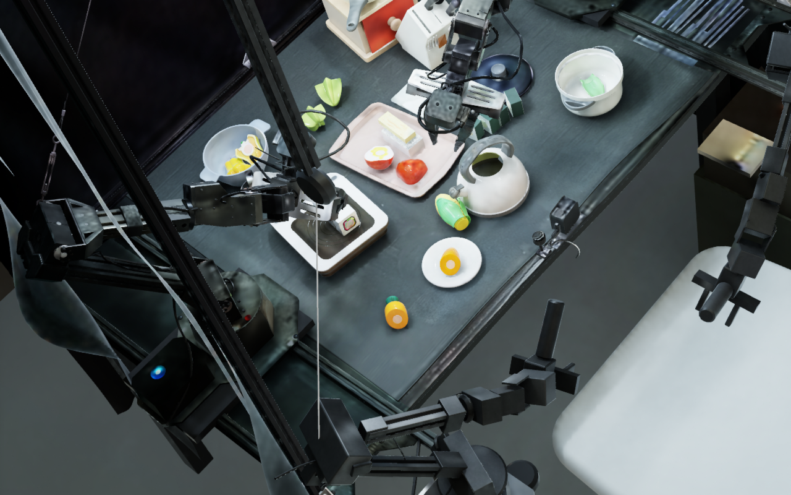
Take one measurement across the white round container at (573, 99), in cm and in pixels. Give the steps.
Real size: about 11.6 cm
Edge pixels: (559, 92), (623, 71)
Apparent size = sqrt((623 - 559)^2 + (92 - 71)^2) = 67 px
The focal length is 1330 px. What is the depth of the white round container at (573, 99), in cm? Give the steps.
Distance from the camera = focal length * real size / apparent size = 1330 * 11.6 / 67 = 230.3 cm
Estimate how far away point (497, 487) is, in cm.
182.9
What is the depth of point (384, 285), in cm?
219.1
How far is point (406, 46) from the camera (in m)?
2.481
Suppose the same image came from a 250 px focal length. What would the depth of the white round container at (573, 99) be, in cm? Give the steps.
Distance from the camera = focal length * real size / apparent size = 250 * 11.6 / 67 = 43.3 cm
